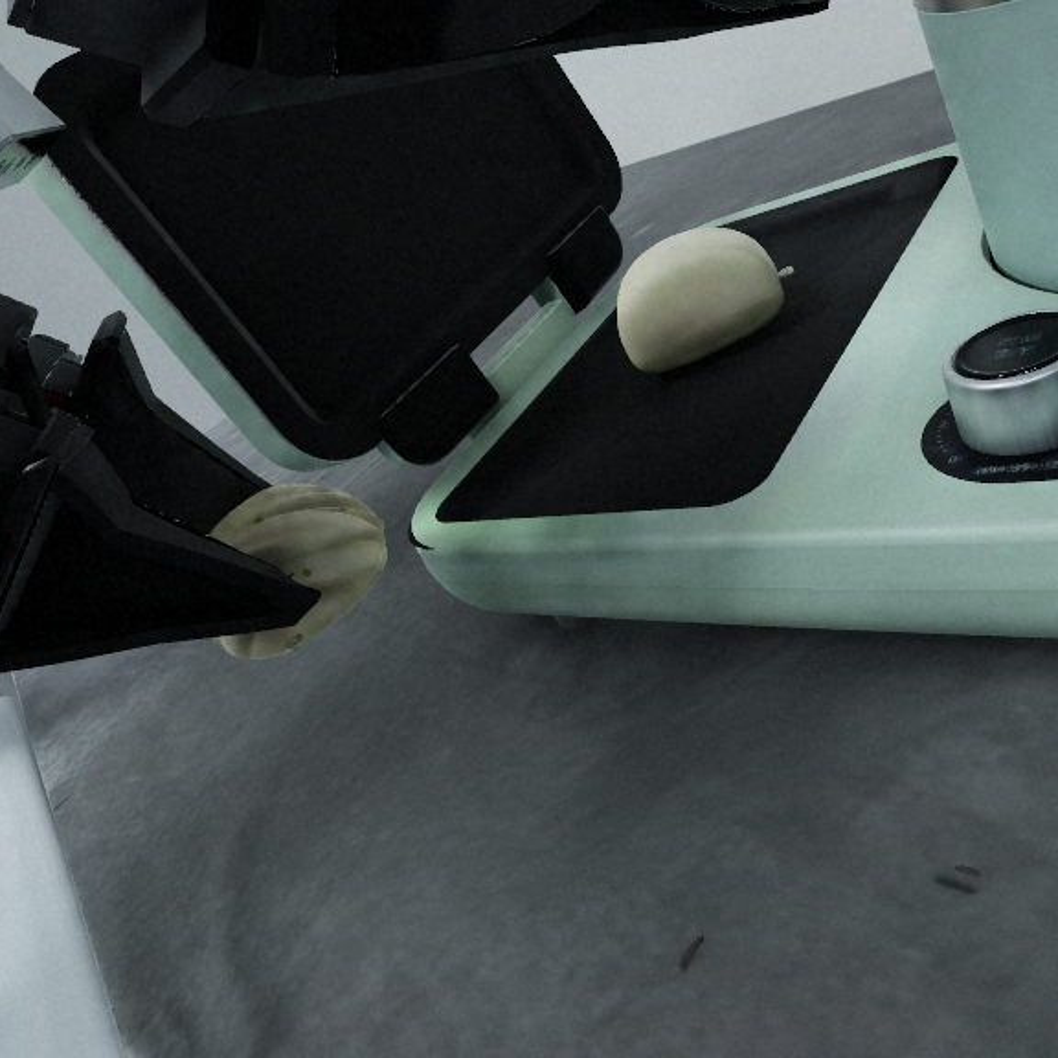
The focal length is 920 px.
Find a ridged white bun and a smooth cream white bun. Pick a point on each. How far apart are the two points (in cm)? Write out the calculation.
Ridged white bun: pixel (337, 559), depth ~ 24.9 cm
Smooth cream white bun: pixel (667, 329), depth ~ 35.1 cm
Difference in the image plane ~ 13.8 cm
Depth difference = 35.1 - 24.9 = 10.2 cm
Straight-line distance = sqrt(difference in the image plane**2 + depth difference**2) = sqrt(13.8**2 + 10.2**2) = 17.2 cm
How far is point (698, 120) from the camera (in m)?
0.884
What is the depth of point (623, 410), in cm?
36.8
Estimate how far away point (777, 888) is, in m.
0.220
